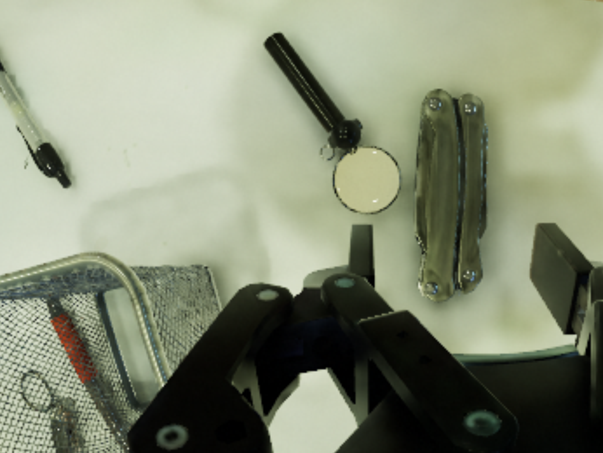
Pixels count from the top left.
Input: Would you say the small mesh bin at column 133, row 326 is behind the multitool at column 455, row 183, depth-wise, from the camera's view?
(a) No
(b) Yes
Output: b
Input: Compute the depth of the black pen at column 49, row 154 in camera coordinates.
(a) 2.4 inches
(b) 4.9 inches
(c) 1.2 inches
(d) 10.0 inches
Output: d
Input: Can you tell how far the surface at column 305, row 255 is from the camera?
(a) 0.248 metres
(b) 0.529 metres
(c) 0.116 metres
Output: a
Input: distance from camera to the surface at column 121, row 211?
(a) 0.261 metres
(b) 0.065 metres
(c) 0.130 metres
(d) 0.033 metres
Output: a
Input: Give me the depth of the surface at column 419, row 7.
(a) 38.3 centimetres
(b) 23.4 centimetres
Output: b
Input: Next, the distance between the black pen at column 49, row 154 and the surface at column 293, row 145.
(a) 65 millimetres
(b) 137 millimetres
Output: b
